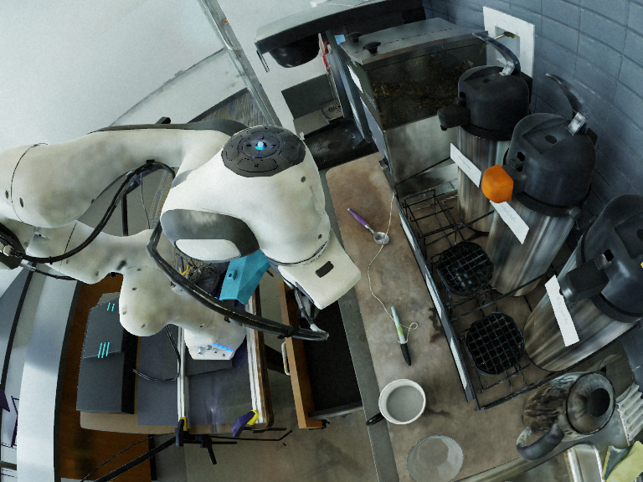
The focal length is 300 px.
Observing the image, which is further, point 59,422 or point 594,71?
point 59,422

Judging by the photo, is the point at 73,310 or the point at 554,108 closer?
the point at 554,108

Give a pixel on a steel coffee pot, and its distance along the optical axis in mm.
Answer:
(544, 410), 304 mm

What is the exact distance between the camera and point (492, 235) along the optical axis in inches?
19.02

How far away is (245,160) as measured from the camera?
0.741 ft

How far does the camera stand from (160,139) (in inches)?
12.39

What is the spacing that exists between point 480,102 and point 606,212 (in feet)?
0.873

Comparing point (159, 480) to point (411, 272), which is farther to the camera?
point (159, 480)

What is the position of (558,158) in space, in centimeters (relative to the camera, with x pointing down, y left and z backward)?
(-10.1, -29.0, -27.0)

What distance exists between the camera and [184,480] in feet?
4.061

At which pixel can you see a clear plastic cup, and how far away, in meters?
(441, 453), 0.430 meters

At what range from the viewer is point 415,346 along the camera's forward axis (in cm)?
57.8

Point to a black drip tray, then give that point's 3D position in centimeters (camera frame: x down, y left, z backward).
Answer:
(472, 360), at (20.1, -25.5, -42.6)

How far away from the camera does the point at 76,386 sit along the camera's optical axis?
106.6cm

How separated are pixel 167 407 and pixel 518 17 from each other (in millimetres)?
1392

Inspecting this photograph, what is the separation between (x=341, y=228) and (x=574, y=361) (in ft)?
2.148

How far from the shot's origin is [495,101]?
1.237 ft

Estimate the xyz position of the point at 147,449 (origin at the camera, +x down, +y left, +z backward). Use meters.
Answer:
(1.311, 1.090, -1.302)

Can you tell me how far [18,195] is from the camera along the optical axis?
0.702 ft

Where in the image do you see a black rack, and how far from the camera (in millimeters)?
(430, 284), 576 millimeters

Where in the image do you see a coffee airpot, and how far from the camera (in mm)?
(528, 221), 358 mm

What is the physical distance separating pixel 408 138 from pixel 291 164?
1.469ft
